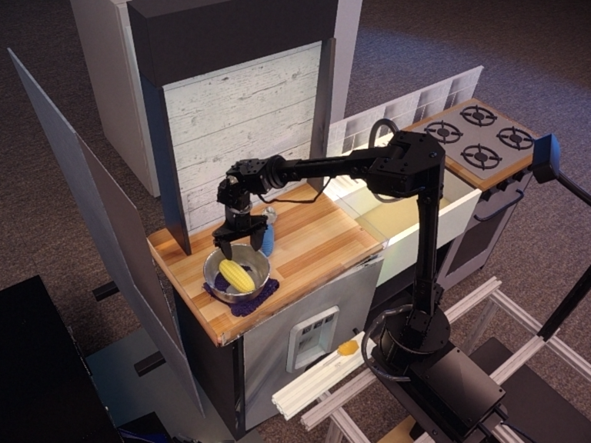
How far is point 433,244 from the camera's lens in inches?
24.53

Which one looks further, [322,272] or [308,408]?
[308,408]

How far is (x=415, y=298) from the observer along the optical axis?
27.35 inches

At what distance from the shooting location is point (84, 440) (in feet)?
3.008

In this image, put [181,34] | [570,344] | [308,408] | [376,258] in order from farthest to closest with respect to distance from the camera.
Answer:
[570,344]
[308,408]
[376,258]
[181,34]

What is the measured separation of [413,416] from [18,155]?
1.820 metres

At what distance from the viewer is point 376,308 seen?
148.4cm

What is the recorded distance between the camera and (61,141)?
0.959m

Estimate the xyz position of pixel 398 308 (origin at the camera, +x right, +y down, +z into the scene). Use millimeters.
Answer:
(160, 135, 757)

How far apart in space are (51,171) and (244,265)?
4.243 feet

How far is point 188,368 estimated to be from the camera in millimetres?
1020

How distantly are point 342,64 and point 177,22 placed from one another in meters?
1.344

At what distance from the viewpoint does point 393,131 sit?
1057mm

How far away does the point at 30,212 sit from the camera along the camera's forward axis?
1708 millimetres

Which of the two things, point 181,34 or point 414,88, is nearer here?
point 181,34

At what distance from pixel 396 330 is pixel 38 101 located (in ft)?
2.640

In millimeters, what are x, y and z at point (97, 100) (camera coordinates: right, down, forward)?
(-749, -458, 1839)
